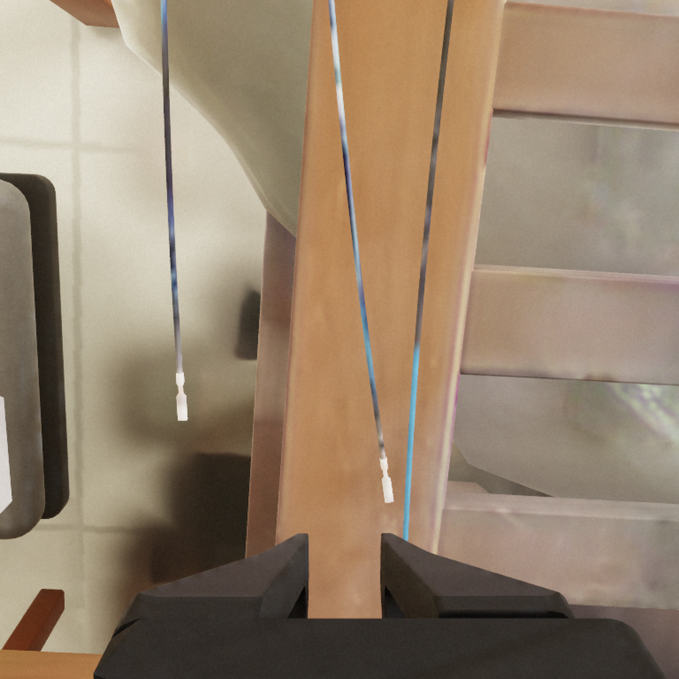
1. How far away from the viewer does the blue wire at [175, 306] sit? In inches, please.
roughly 7.7 in
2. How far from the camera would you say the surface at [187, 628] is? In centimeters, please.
roughly 9.3 cm
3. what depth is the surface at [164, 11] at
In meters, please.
roughly 0.179 m
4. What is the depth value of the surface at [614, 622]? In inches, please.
roughly 3.7 in
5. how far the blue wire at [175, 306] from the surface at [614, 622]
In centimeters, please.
roughly 13.8 cm
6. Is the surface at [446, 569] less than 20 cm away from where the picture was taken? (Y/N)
Y
